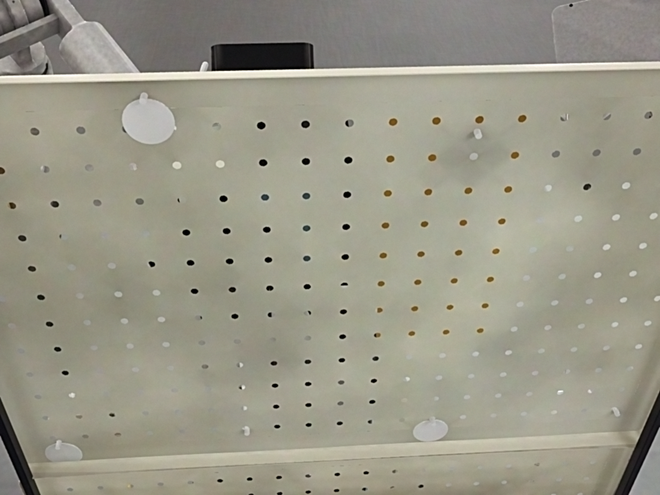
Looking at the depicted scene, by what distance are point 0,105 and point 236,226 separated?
174 millimetres

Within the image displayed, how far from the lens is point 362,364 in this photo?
0.65 meters

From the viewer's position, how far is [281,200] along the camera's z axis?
536mm

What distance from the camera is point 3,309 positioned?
583mm

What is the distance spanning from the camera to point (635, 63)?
1.579 ft

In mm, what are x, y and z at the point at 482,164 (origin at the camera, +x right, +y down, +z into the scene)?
(106, -58, 529)

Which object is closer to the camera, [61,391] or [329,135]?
[329,135]

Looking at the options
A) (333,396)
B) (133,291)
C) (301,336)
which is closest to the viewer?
(133,291)

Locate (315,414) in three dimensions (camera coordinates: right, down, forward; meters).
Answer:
(-0.013, 0.153, 0.693)

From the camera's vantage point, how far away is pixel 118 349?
62.1 cm

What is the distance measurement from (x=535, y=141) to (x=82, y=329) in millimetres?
375

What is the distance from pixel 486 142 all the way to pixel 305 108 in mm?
127

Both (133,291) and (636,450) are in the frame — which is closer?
(133,291)

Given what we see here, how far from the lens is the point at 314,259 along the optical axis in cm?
57.3

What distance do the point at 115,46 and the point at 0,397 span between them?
0.59 metres

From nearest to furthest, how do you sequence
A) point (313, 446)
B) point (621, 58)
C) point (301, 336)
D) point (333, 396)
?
point (301, 336) → point (333, 396) → point (313, 446) → point (621, 58)

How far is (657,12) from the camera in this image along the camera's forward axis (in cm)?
107.5

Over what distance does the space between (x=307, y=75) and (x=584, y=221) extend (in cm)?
24.6

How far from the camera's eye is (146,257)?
560mm

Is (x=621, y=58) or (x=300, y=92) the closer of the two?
(x=300, y=92)

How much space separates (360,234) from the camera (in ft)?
1.84

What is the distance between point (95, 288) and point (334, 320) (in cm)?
18.9

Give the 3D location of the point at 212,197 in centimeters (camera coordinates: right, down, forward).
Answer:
(-8.2, -3.5, 53.0)
